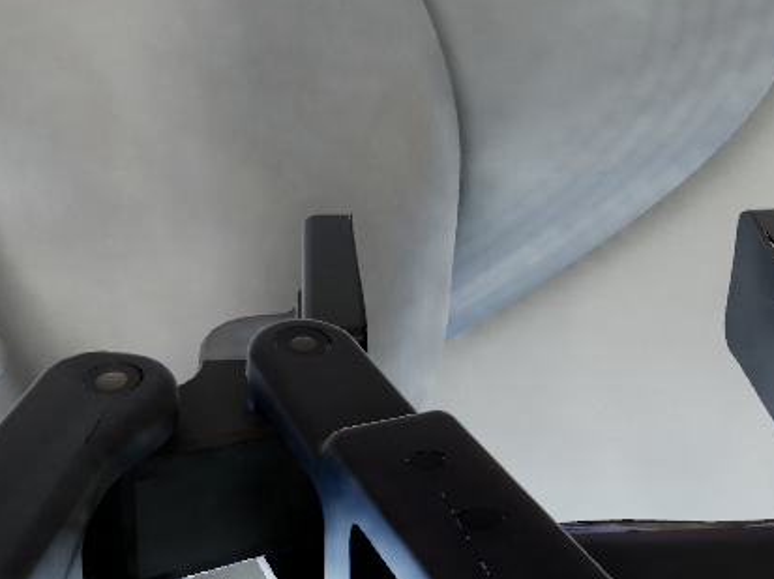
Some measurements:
**Question:** What offset, measured in the gripper's frame, separates the fingertips from the spot at pixel (x=62, y=102)?
**Answer:** left: 7.3 cm / up: 1.5 cm / forward: 3.5 cm

